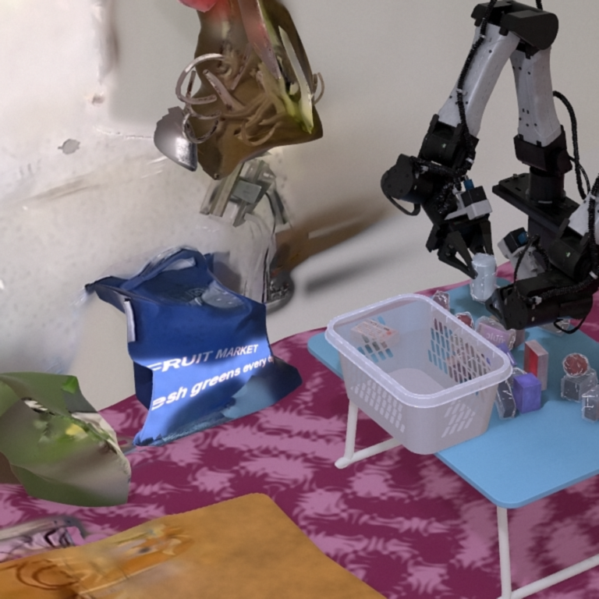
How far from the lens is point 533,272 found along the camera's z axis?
3.09 m

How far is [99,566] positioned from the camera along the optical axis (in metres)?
3.24

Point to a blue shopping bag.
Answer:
(175, 309)

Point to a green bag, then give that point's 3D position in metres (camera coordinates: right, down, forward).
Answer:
(62, 434), at (-0.380, 0.217, 3.196)

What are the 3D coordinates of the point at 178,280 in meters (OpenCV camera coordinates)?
(-0.220, -0.035, 3.608)

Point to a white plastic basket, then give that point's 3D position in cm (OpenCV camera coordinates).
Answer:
(398, 381), at (16.4, 13.5, 329.0)

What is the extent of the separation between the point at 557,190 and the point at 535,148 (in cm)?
11.0

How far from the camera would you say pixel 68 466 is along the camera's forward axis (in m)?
3.29

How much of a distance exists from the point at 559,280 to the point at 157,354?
86.1 centimetres

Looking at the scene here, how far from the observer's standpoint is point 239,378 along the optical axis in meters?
3.63

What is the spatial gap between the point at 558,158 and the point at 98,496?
98.5 cm

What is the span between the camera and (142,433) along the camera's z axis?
3.58 meters

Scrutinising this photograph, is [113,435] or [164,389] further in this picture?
[164,389]

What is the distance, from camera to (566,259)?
2973mm

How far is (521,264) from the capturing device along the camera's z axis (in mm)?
3096

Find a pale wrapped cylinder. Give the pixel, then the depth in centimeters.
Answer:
(487, 281), 320.4 centimeters

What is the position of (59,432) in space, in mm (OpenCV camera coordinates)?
(-385, 213, 3194)

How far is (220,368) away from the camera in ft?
11.81

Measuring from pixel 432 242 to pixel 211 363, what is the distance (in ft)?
1.82

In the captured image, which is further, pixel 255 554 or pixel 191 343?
pixel 191 343
